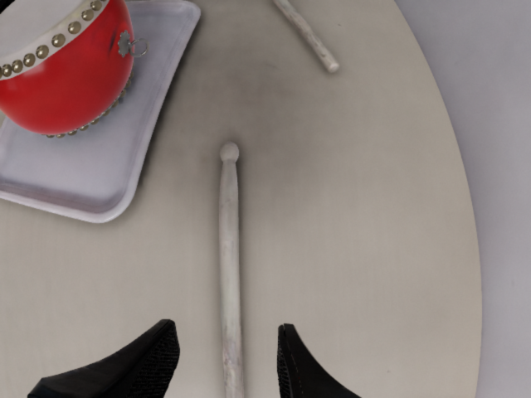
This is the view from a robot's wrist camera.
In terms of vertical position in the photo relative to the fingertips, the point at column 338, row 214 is further up.
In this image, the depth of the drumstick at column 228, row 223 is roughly 19 centimetres.
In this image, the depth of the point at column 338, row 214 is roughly 21 centimetres.
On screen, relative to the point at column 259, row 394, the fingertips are higher.
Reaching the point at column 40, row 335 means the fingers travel 18 centimetres left, 6 centimetres down and 4 centimetres forward.
